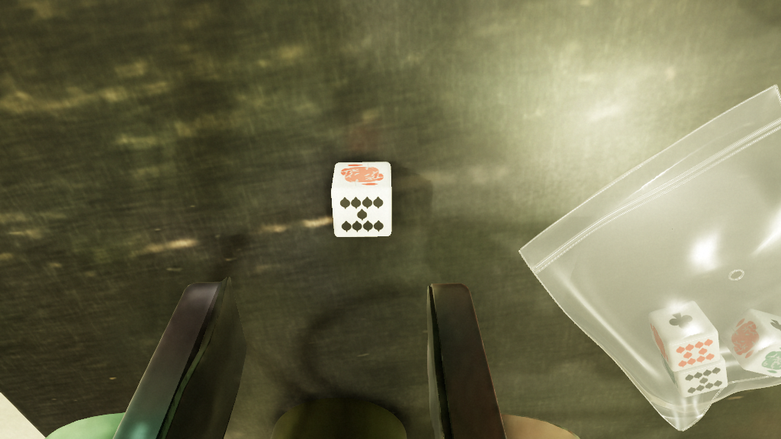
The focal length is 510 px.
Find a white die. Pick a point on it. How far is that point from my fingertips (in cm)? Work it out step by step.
Where the fingertips would meet: pixel (334, 315), depth ≈ 9.6 cm
White die: pixel (354, 205), depth ≈ 13.5 cm
Ahead = object depth - fingertip depth = 13.5 - 9.6 = 3.9 cm
Right of the fingertips ≈ 0.1 cm
Down from the fingertips ≈ -2.2 cm
Straight-line distance = sqrt(ahead^2 + right^2 + down^2) = sqrt(3.9^2 + 0.1^2 + (-2.2)^2) = 4.5 cm
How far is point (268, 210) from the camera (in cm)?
15.7
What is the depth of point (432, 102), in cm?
13.8
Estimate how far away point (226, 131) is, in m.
0.142
